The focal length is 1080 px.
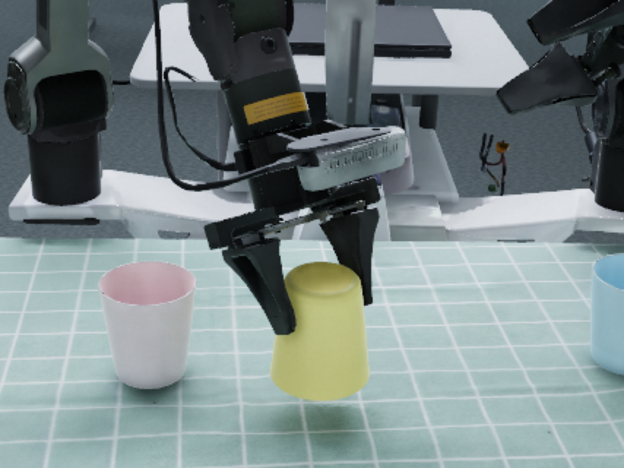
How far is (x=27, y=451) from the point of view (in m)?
0.775

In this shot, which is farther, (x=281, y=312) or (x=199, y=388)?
(x=199, y=388)

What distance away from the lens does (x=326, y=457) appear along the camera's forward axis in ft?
2.549

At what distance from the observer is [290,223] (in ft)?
2.578

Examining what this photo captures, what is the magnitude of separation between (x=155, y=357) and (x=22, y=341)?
14.9 cm

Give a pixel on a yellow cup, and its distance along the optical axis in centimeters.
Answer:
(335, 353), 77.5 centimeters

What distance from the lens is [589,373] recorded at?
892 millimetres

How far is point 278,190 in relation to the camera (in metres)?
0.760

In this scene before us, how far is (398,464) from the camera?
0.774m

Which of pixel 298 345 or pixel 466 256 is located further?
pixel 466 256

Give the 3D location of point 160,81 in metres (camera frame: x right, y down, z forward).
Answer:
(-0.108, -0.108, 0.762)

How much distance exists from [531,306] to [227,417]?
1.077ft

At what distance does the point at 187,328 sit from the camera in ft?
2.763

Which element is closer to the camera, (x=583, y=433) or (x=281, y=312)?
(x=281, y=312)

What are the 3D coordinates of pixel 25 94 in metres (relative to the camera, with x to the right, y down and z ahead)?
(-0.276, -0.134, 1.032)

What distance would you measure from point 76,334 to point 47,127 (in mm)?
243

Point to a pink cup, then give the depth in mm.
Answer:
(139, 348), 826 mm

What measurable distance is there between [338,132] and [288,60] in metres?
0.077

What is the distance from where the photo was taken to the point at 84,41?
104.1 centimetres
